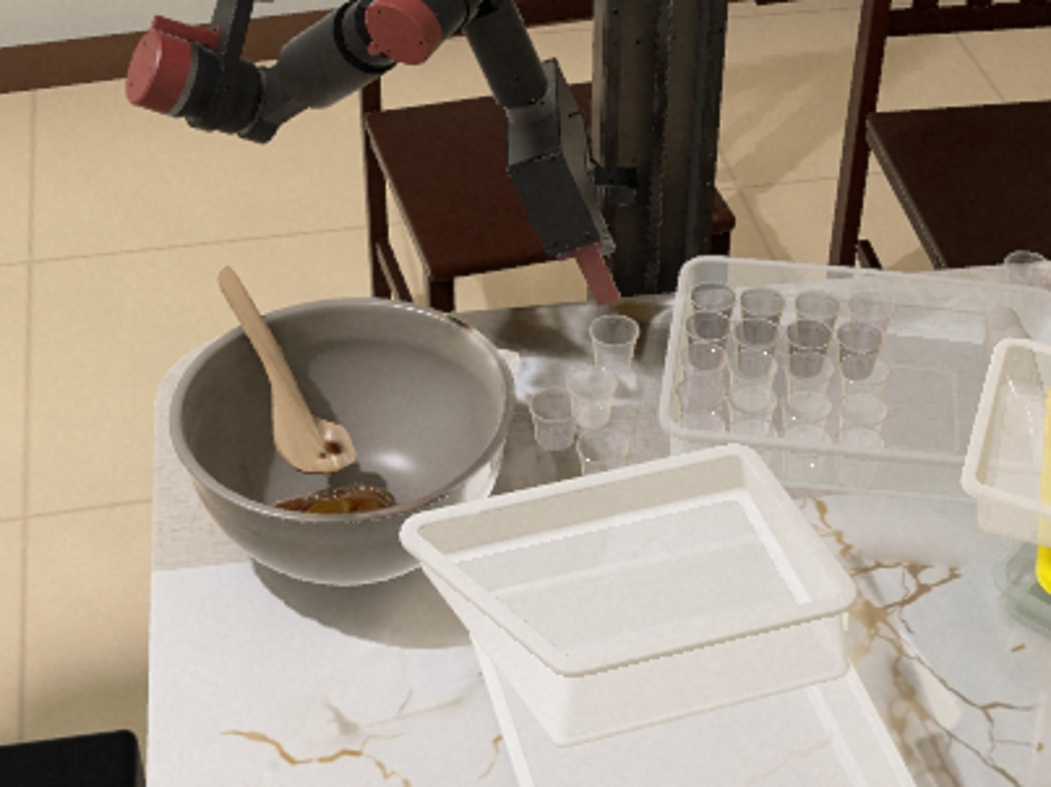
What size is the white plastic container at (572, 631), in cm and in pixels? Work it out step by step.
Actual size: about 25.7 cm
Opposite edges: (472, 635), (826, 546)
Apparent size = sqrt((826 - 472)^2 + (635 - 546)^2) = 365 px
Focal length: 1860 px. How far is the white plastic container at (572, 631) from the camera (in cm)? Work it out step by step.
Distance from the camera = focal length * actual size / apparent size = 1860 * 25.7 / 365 = 131.0 cm
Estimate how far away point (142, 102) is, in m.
1.46
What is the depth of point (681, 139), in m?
2.12
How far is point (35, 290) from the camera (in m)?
2.96
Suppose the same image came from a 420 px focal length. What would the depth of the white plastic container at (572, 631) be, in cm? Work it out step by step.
Distance from the camera = focal length * actual size / apparent size = 420 * 25.7 / 365 = 29.6 cm
